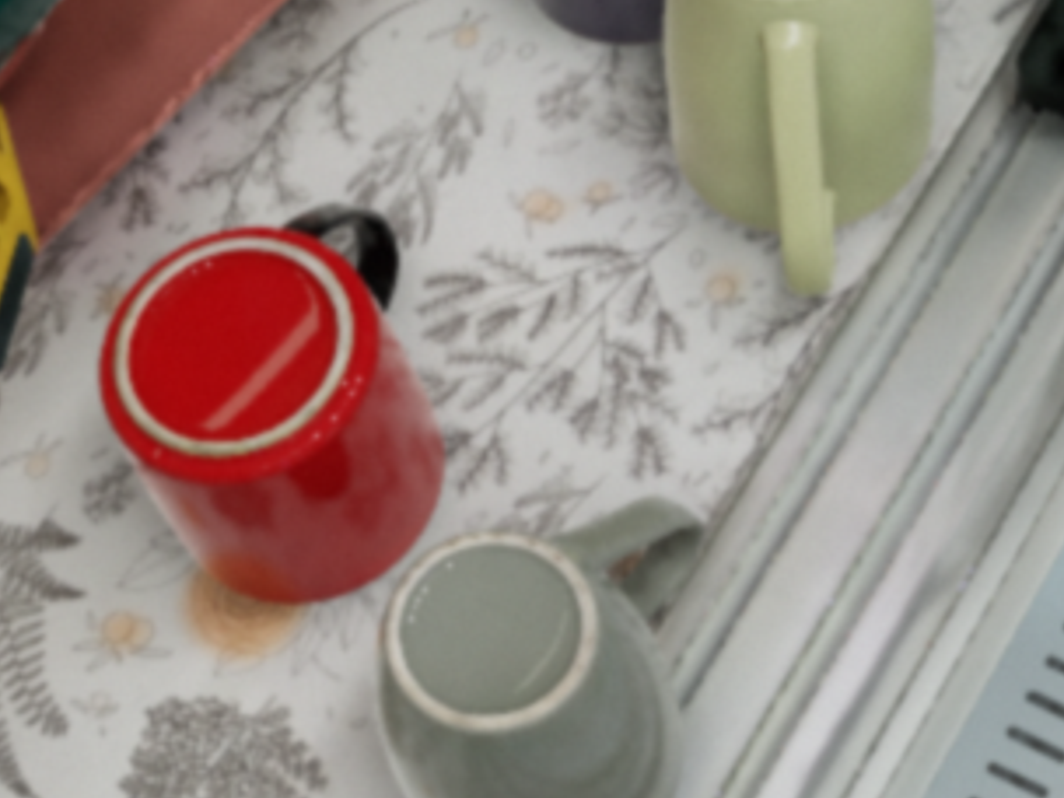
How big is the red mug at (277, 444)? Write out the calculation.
Real size ≈ 11.5 cm
Edges: (228, 231), (314, 601)
Apparent size = √((314 − 228)² + (601 − 231)²) = 380 px
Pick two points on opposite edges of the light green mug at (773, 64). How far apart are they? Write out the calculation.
Real size ≈ 7.8 cm
Edges: (665, 64), (933, 64)
Apparent size = 933 − 665 = 268 px
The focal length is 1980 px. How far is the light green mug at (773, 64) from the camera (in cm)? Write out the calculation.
Distance from the camera = focal length × real size ÷ apparent size = 1980 × 7.8 ÷ 268 = 57.6 cm
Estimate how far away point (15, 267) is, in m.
0.425
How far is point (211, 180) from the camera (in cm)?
68.1
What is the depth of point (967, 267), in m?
0.607
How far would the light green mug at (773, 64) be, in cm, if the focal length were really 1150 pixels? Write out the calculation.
Distance from the camera = focal length × real size ÷ apparent size = 1150 × 7.8 ÷ 268 = 33.5 cm
